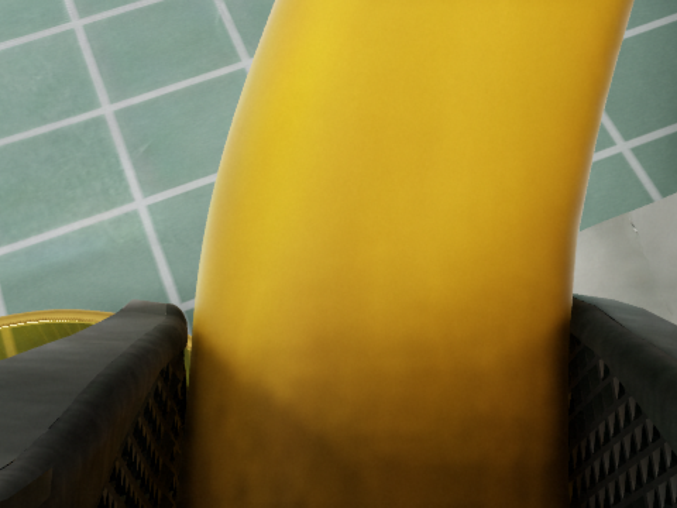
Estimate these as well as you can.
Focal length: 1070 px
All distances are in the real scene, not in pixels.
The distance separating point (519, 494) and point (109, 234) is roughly 25.1 centimeters.
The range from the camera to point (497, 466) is 7.8 centimeters.
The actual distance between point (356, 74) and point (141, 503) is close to 3.7 centimeters.
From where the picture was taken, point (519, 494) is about 7.9 centimeters away.
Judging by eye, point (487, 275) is 8.1 centimeters from the camera.
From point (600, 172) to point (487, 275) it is 24.9 centimeters.
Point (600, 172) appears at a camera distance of 31.9 centimeters.
